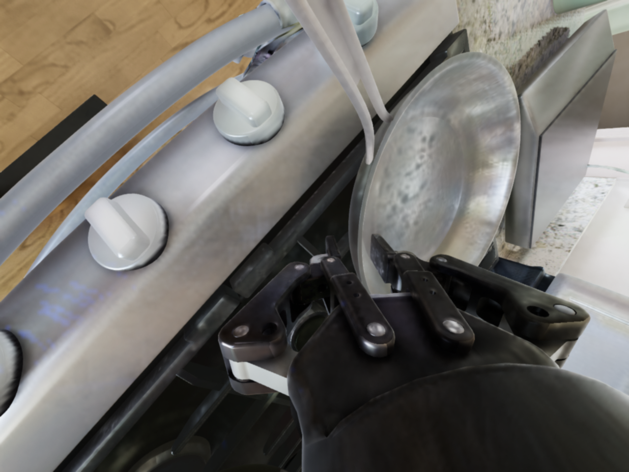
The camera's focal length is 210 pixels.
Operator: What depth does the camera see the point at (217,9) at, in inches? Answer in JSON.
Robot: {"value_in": 32.5}
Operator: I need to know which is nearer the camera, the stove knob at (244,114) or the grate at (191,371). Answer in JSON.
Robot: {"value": "stove knob"}
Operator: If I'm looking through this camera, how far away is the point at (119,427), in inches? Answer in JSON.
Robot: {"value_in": 6.6}
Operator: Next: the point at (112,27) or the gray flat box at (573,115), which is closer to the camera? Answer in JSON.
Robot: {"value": "gray flat box at (573,115)"}
